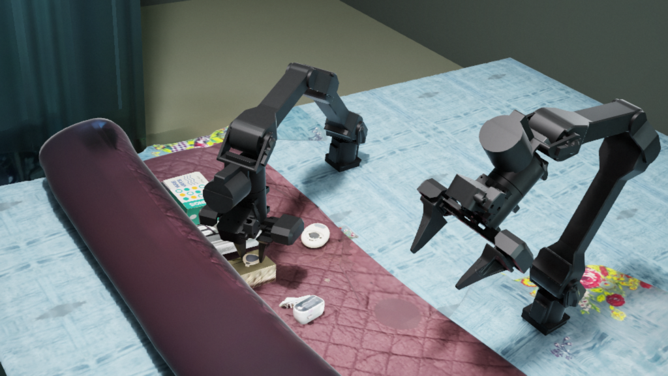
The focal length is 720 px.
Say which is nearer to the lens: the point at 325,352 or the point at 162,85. the point at 325,352
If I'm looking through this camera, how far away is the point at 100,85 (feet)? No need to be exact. about 6ft
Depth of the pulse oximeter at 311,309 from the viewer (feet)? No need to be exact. about 4ft
